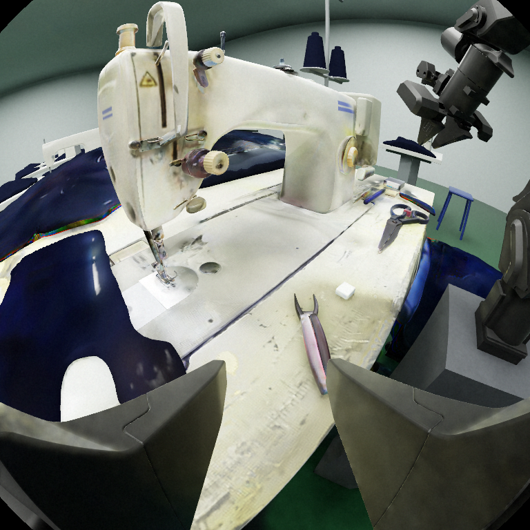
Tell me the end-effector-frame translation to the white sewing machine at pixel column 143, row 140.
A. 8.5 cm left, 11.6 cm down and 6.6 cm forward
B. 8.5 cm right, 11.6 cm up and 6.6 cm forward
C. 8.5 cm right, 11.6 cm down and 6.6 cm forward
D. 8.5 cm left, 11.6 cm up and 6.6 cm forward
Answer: D
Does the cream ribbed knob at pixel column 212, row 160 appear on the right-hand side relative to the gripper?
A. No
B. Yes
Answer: A
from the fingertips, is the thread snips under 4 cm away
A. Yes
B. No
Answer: B
